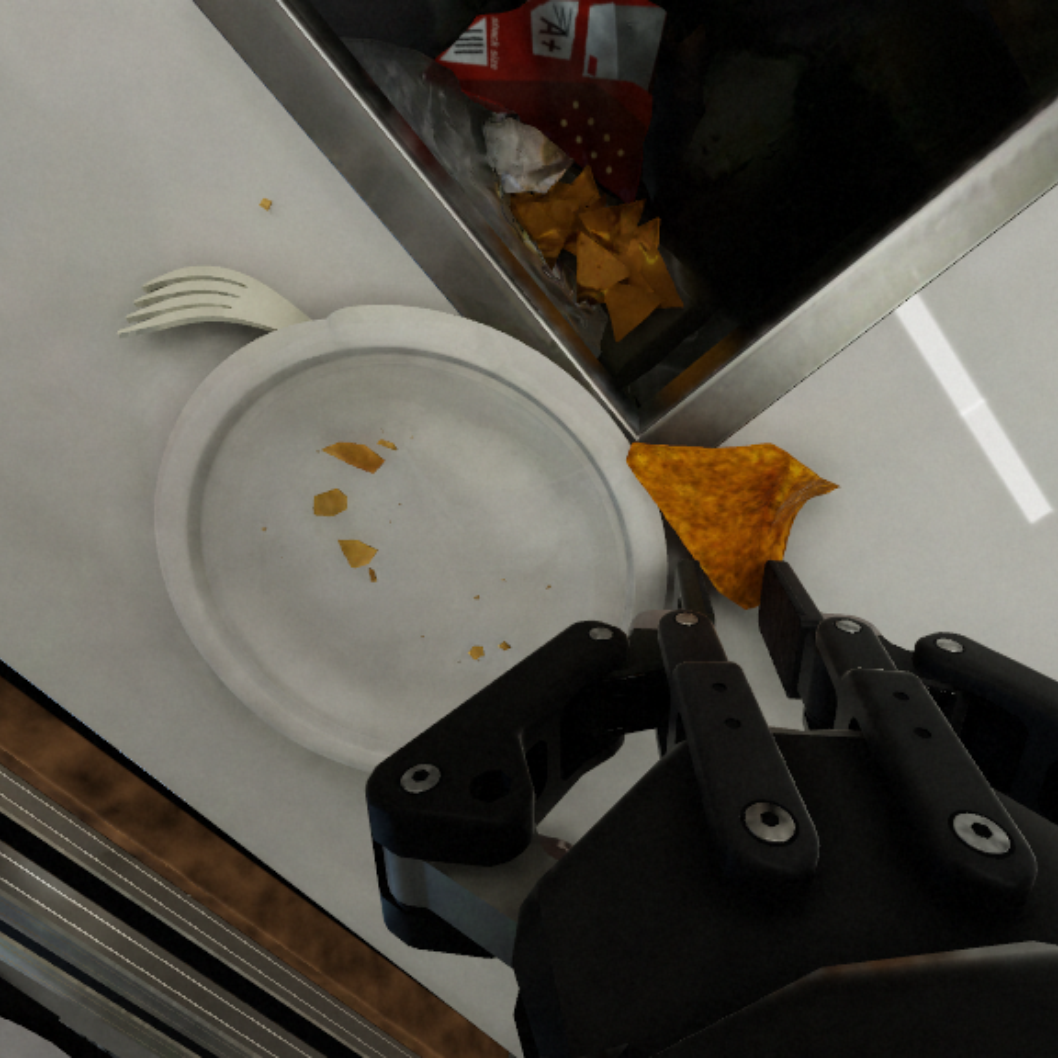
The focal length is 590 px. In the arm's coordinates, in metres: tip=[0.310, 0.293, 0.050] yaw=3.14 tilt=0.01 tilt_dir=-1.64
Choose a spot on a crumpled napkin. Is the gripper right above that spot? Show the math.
Crumpled napkin: pixel (529, 164)
Going straight down, the gripper lands at: (722, 572)
Gap right in the picture ≈ -0.104 m
Gap up in the picture ≈ 0.173 m
Picture right, in the arm's axes = (cos(yaw), sin(yaw)) = (cos(3.14), sin(3.14)) = (-1.000, 0.002)
Picture up, in the arm's axes = (-sin(yaw), cos(yaw)) = (-0.002, -1.000)
Move = gap right · picture right + gap up · picture up = -0.104 · (-1.000, 0.002) + 0.173 · (-0.002, -1.000) = (0.104, -0.173) m
Goal = tip + move = (0.310, 0.293) + (0.104, -0.173) = (0.414, 0.120) m
Distance to move = √(0.104² + (-0.173)²) = 0.202 m
Lined up (within 0.02 m)? 0.202 ≥ 0.02, so no
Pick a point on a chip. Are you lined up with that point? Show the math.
Chip: pixel (597, 261)
Going straight down, the gripper lands at: (722, 572)
Gap right in the picture ≈ -0.057 m
Gap up in the picture ≈ 0.114 m
Picture right, in the arm's axes = (cos(yaw), sin(yaw)) = (cos(3.14), sin(3.14)) = (-1.000, 0.002)
Picture up, in the arm's axes = (-sin(yaw), cos(yaw)) = (-0.002, -1.000)
Move = gap right · picture right + gap up · picture up = -0.057 · (-1.000, 0.002) + 0.114 · (-0.002, -1.000) = (0.057, -0.114) m
Goal = tip + move = (0.310, 0.293) + (0.057, -0.114) = (0.367, 0.179) m
Distance to move = √(0.057² + (-0.114)²) = 0.127 m
Lined up (within 0.02 m)? 0.127 ≥ 0.02, so no
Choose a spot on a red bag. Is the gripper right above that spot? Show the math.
Red bag: pixel (574, 54)
Going straight down, the gripper lands at: (722, 572)
Gap right in the picture ≈ -0.069 m
Gap up in the picture ≈ 0.215 m
Picture right, in the arm's axes = (cos(yaw), sin(yaw)) = (cos(3.14), sin(3.14)) = (-1.000, 0.002)
Picture up, in the arm's axes = (-sin(yaw), cos(yaw)) = (-0.002, -1.000)
Move = gap right · picture right + gap up · picture up = -0.069 · (-1.000, 0.002) + 0.215 · (-0.002, -1.000) = (0.069, -0.215) m
Goal = tip + move = (0.310, 0.293) + (0.069, -0.215) = (0.379, 0.078) m
Distance to move = √(0.069² + (-0.215)²) = 0.226 m
Lined up (within 0.02 m)? 0.226 ≥ 0.02, so no
